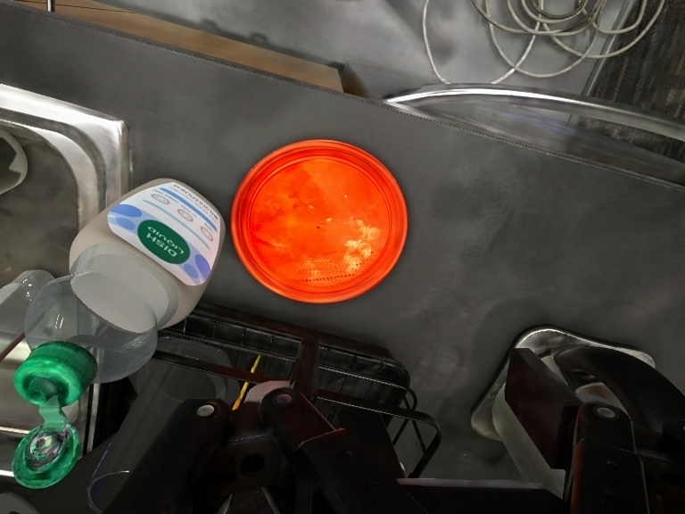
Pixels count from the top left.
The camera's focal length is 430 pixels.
sideways and vertical correction to aim the gripper at the orange plate at column 292, row 210? Roughly is fine.
Answer: 7 cm left and 2 cm up, roughly.
What distance is the black dish holder at column 241, row 320 from the camera at? Roughly is fine.
Answer: It's roughly 39 cm from the lens.
How far is the black plate rack at column 336, row 399 from the fingertips, broken down into sideways, up-down and forward-back? Roughly is fine.
Answer: 3 cm left, 11 cm down and 15 cm forward in the hand's frame.
